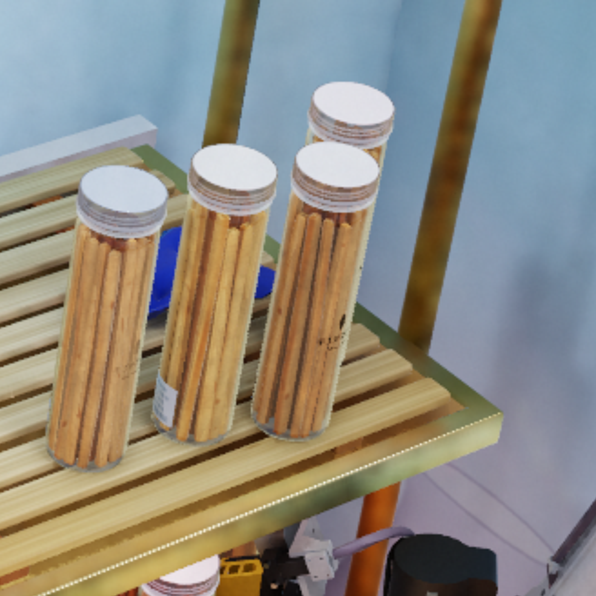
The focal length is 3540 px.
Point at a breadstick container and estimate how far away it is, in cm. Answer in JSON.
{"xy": [293, 364], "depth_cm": 230.7}
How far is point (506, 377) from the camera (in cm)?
285.3
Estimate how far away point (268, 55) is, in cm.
275.1
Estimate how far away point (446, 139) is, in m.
2.40
